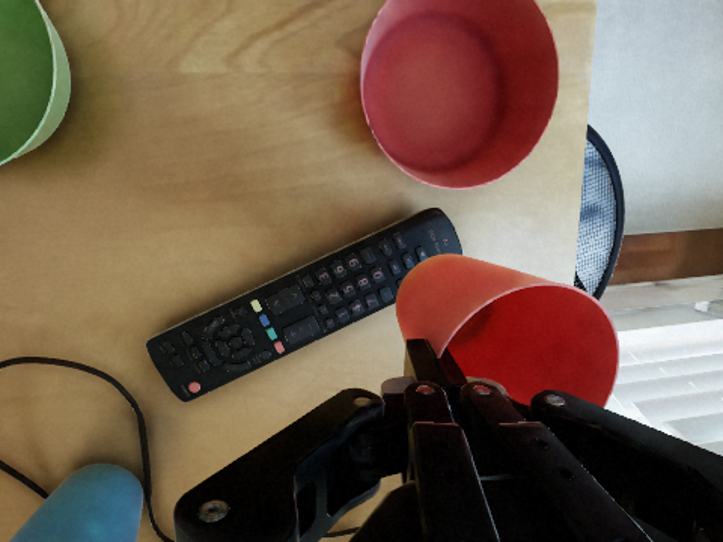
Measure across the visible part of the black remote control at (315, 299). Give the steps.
Real size ≈ 21.3 cm
Opposite edges: (159, 374), (456, 232)
Apparent size = √((456 − 159)² + (374 − 232)²) = 329 px
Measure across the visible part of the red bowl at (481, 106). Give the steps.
Real size ≈ 11.9 cm
Opposite edges: (359, 94), (557, 94)
Apparent size = 557 − 359 = 198 px
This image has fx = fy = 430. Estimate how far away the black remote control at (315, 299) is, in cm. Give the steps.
Distance from the camera = focal length × real size ÷ apparent size = 430 × 21.3 ÷ 329 = 27.8 cm
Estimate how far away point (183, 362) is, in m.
0.274
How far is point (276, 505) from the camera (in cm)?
7.9
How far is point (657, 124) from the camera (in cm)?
114.9
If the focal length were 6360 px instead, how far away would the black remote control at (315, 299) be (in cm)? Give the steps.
Distance from the camera = focal length × real size ÷ apparent size = 6360 × 21.3 ÷ 329 = 411.8 cm
